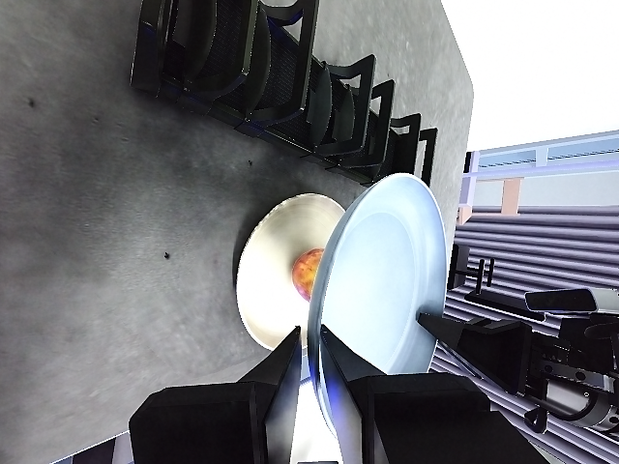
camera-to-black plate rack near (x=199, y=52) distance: 16 cm
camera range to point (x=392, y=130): 37 cm
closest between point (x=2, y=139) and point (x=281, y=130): point (x=2, y=139)
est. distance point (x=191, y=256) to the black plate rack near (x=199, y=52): 17 cm
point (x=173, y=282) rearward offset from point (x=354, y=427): 13 cm
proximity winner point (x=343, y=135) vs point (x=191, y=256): point (x=191, y=256)
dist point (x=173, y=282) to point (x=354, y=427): 19 cm
